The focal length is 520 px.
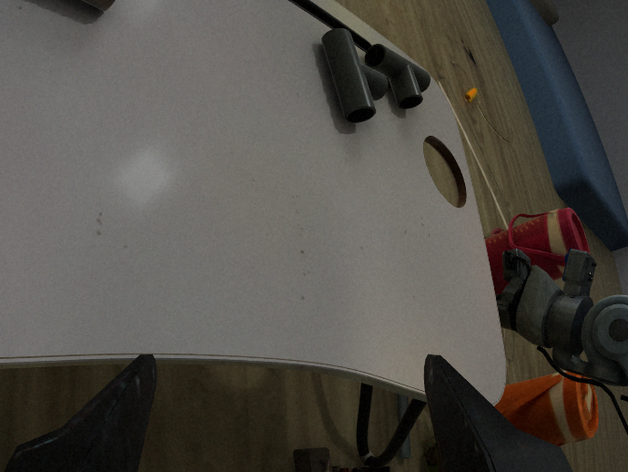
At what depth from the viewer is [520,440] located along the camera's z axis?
0.213ft

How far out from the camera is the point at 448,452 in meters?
0.078

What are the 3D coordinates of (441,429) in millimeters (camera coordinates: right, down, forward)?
(22, 33, 83)

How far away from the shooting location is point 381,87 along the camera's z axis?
0.440m

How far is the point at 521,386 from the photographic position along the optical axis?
810 millimetres

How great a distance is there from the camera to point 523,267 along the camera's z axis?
2.183 feet

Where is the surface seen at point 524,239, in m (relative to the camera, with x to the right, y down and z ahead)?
(0.431, 0.001, 1.001)

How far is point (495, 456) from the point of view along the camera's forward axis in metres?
0.062

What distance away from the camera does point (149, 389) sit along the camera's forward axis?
0.090m

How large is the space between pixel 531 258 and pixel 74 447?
3.409ft

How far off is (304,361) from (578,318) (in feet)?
1.418

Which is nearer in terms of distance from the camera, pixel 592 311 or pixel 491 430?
pixel 491 430

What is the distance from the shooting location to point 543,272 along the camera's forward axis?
611mm

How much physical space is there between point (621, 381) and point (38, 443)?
60.5 centimetres

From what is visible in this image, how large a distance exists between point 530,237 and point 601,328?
50.5cm

